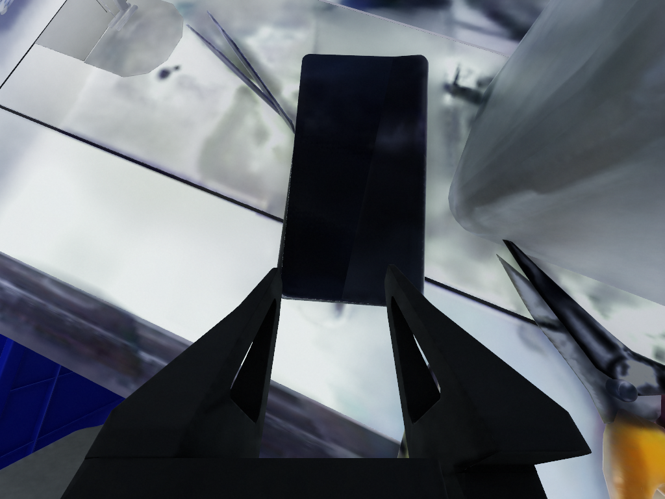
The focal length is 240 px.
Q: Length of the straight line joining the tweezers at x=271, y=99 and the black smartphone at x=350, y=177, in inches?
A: 3.2
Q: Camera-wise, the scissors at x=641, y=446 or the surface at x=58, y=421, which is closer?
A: scissors at x=641, y=446
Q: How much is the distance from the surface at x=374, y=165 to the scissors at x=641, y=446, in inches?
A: 7.8
